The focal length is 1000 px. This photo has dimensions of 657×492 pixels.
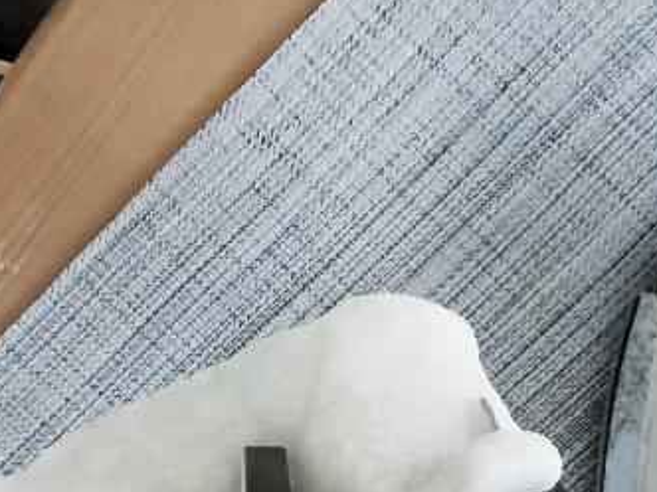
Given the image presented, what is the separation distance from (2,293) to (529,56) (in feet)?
0.666

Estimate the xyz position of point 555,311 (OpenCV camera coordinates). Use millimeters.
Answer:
(78, 23, 354)

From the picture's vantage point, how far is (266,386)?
16.6cm

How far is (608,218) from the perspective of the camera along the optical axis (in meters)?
0.352

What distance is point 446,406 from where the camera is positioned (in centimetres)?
16.3

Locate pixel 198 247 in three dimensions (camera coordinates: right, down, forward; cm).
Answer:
(-4.6, 0.1, 35.3)

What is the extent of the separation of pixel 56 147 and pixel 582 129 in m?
0.183

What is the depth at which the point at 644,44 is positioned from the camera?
1.148ft

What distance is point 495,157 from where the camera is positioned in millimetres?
352

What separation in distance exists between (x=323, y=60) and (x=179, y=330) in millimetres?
107

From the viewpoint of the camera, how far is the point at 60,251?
0.356 m

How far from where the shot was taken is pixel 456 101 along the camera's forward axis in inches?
13.83

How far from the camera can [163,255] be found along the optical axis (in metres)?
0.353

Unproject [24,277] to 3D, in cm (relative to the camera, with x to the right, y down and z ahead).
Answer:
(-11.0, 1.1, 35.7)

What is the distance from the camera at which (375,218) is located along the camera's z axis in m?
0.354

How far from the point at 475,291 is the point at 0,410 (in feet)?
0.580

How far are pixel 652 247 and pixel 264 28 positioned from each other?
0.153m
